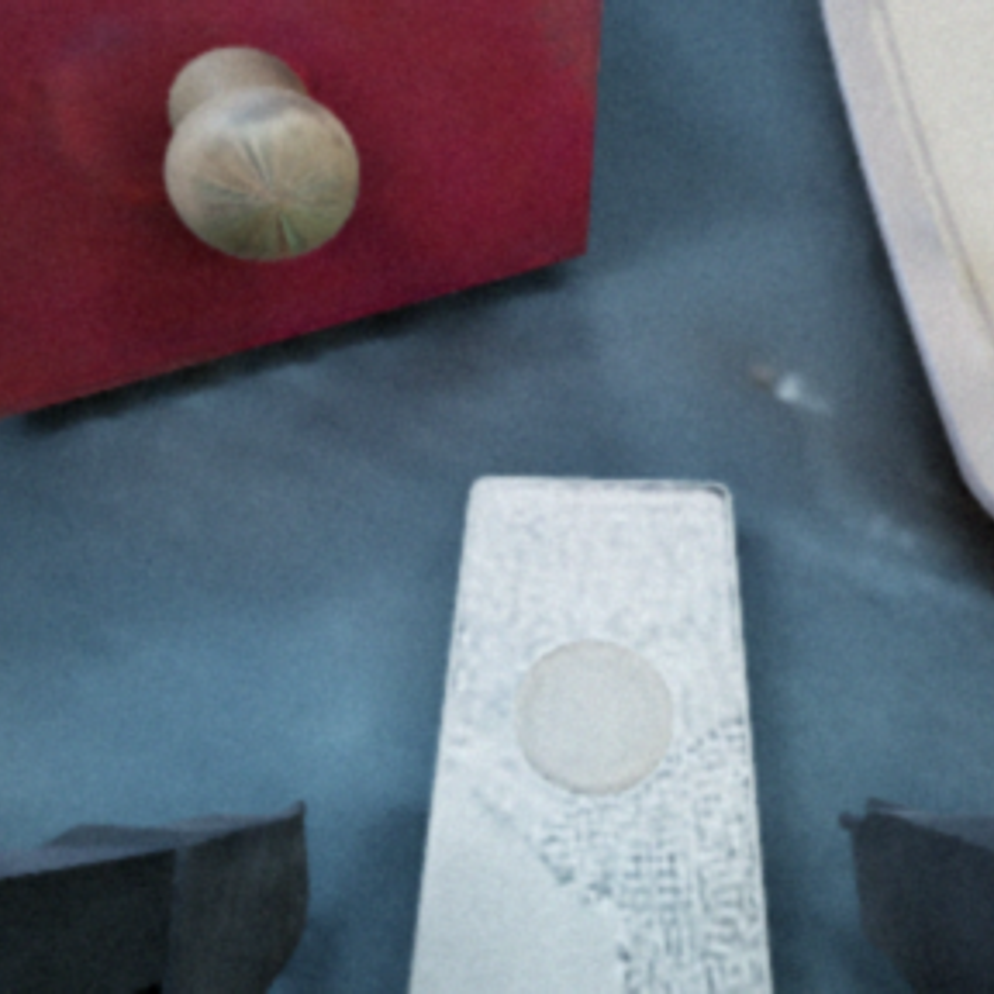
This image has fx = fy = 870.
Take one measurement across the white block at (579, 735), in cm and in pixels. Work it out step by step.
Real span ≈ 3.6 cm
Edges: (442, 735), (748, 735)
Span in pixels = 748 - 442 = 306 px
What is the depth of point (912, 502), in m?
0.15
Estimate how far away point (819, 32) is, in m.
0.23
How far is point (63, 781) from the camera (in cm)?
11.8
